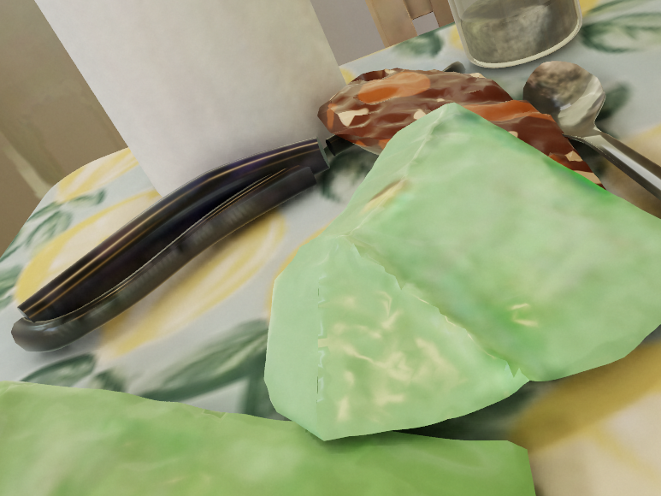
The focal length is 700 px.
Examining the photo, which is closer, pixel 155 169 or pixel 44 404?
pixel 44 404

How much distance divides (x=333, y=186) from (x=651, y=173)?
0.406ft

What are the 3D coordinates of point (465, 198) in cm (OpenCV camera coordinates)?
(3.3, -1.2, 17.0)

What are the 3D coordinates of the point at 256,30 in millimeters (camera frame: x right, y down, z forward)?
(-27, -82, 268)

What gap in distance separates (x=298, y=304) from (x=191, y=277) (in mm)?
95

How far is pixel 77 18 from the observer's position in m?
0.27

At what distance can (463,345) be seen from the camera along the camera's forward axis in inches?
5.55

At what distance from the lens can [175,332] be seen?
23.1 centimetres

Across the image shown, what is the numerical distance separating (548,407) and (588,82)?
0.14 m

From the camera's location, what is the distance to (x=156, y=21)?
0.844 feet

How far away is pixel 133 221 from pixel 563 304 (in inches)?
6.76

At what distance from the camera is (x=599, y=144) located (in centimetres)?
19.8

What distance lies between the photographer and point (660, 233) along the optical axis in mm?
150

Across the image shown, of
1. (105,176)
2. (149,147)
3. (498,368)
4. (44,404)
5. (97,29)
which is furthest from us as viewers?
(105,176)

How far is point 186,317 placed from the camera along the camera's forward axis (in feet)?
0.77

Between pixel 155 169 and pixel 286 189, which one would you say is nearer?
pixel 286 189

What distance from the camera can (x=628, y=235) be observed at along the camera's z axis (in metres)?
0.15
